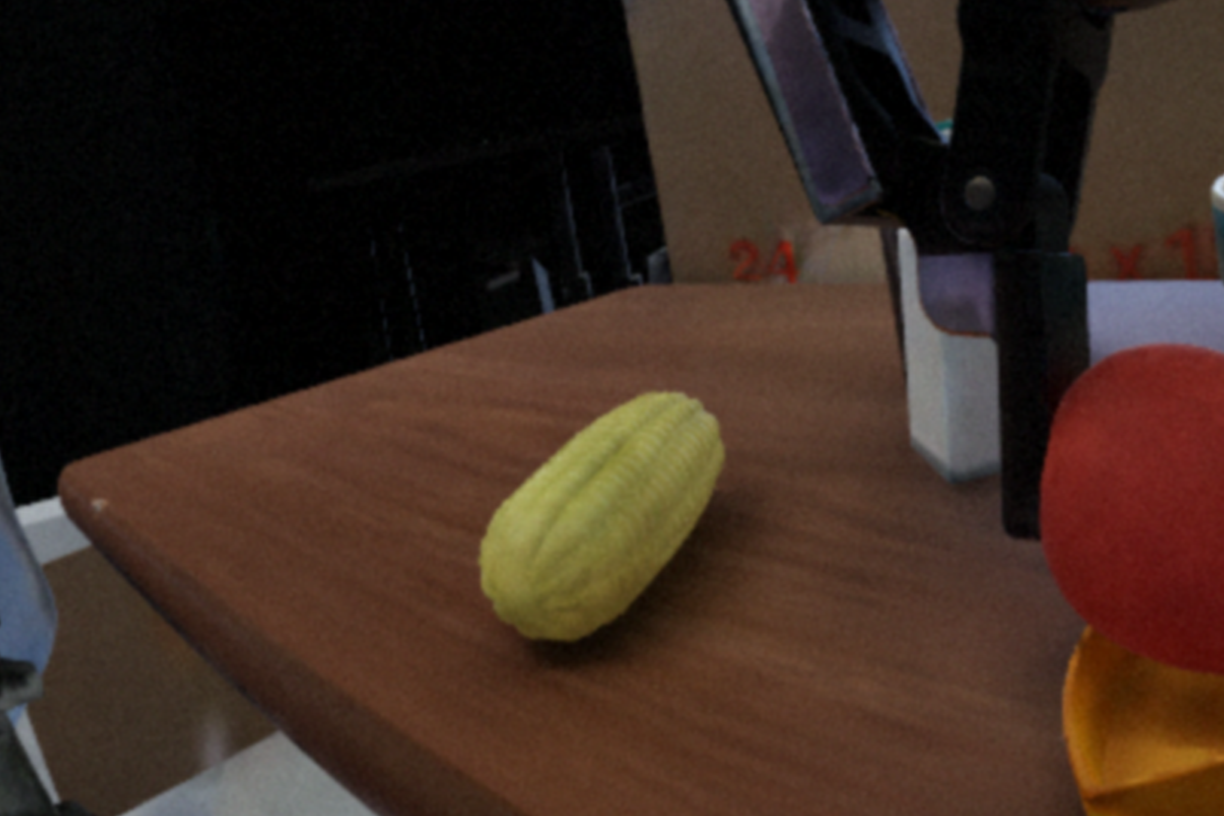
Estimate the camera's range to the maize. (in mm)
Approximately 200 millimeters
How wide is the maize where the fingers would close on it? (in mm)
Approximately 33 millimeters
